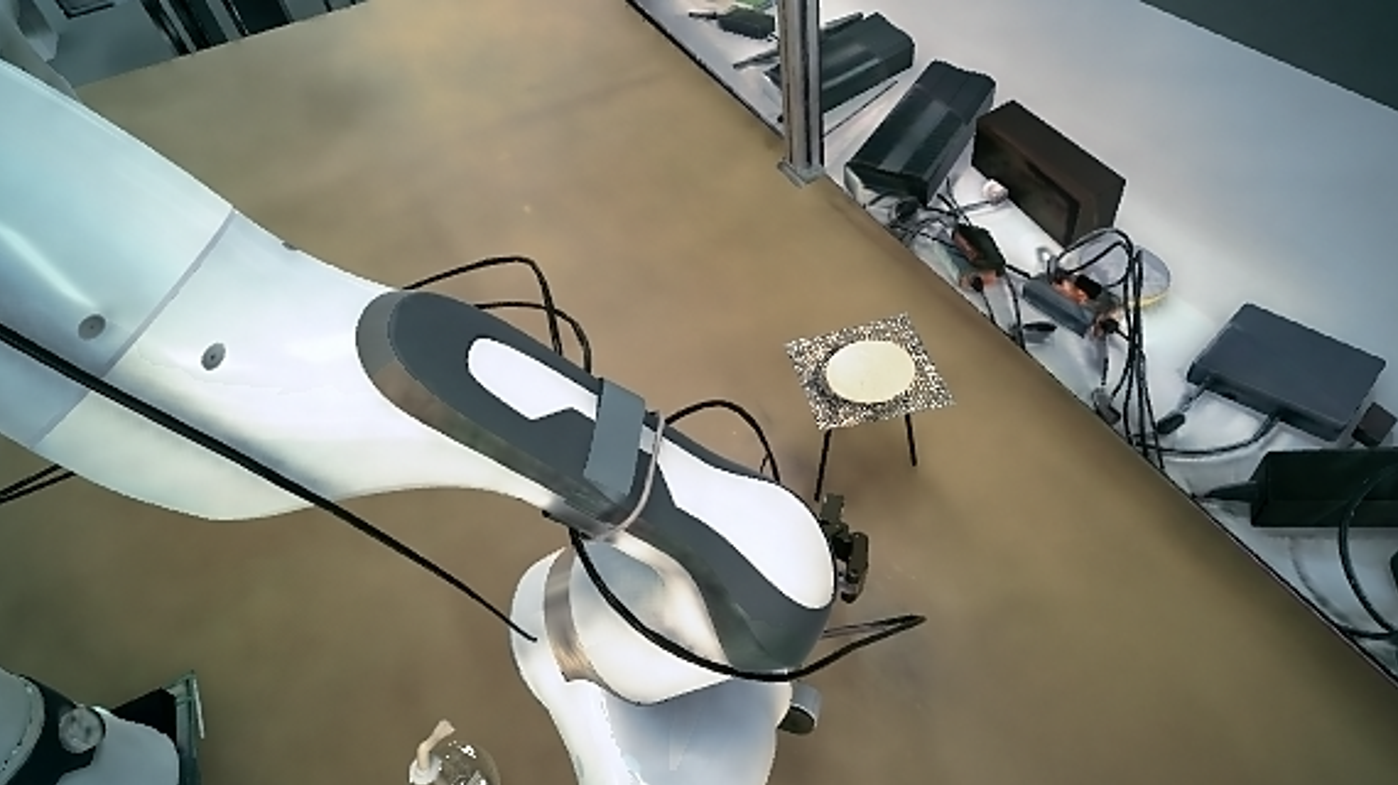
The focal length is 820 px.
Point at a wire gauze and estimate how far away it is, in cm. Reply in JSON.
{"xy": [876, 366], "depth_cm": 76.2}
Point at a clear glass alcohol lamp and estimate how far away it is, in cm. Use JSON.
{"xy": [469, 783], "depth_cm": 62.5}
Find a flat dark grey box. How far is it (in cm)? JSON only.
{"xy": [1335, 383], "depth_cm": 83.2}
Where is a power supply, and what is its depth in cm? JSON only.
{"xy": [886, 165], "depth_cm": 115.3}
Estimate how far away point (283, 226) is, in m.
1.29
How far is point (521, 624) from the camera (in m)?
0.42
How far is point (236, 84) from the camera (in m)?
1.66
